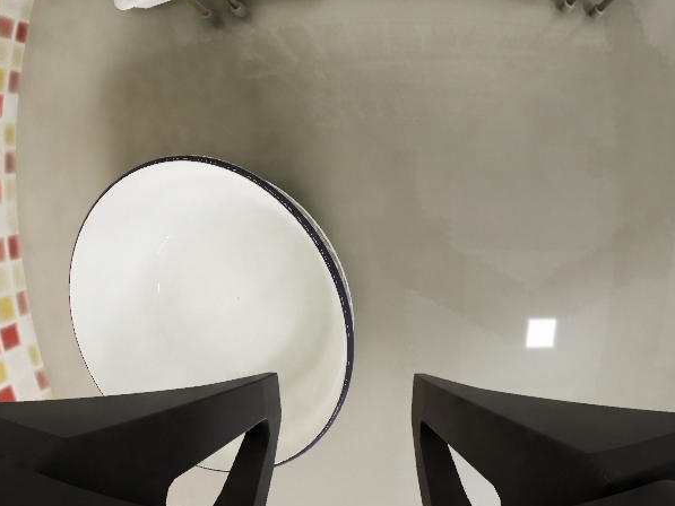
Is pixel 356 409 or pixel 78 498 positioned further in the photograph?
pixel 356 409

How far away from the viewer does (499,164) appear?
18.6cm

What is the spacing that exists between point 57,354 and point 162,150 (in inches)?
8.28

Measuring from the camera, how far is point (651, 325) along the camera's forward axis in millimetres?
179

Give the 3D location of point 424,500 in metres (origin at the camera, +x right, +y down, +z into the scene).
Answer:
(0.019, 0.056, 0.071)

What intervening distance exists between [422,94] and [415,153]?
33 millimetres

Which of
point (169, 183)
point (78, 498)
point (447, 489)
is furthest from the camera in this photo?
point (169, 183)

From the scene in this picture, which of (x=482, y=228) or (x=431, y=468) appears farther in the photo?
(x=482, y=228)

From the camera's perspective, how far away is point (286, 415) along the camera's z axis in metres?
0.192

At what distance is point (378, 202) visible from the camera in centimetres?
20.1

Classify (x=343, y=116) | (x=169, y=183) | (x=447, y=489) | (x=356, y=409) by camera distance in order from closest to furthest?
(x=447, y=489)
(x=169, y=183)
(x=343, y=116)
(x=356, y=409)

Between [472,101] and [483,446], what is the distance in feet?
0.606

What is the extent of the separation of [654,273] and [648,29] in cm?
15.6

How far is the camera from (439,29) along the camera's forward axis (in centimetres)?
18.1

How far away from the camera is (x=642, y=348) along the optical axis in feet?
0.597

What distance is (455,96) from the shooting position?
0.185 metres

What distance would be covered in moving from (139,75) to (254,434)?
0.787ft

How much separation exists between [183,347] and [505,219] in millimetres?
207

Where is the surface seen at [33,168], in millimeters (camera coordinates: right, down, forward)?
(-255, -75, 244)

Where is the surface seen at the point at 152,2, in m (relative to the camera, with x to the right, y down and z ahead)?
(-0.115, -0.155, 0.181)

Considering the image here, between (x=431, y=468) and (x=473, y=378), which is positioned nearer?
(x=431, y=468)

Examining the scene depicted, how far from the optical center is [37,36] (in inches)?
8.99

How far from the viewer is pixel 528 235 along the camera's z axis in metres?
0.188
